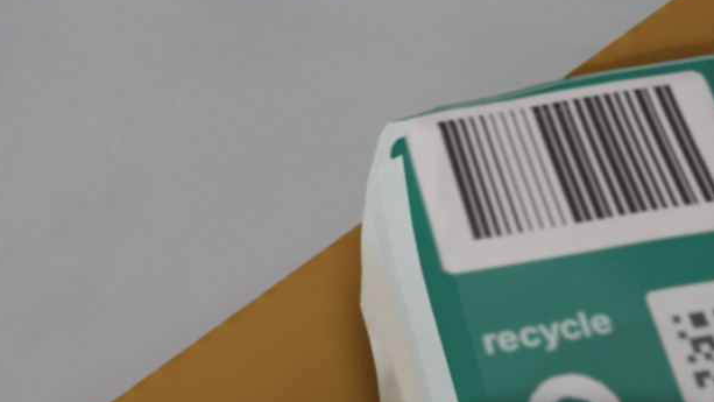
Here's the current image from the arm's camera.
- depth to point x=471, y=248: 108 mm
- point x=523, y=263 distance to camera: 107 mm
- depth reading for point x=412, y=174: 114 mm
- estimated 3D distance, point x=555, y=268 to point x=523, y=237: 5 mm
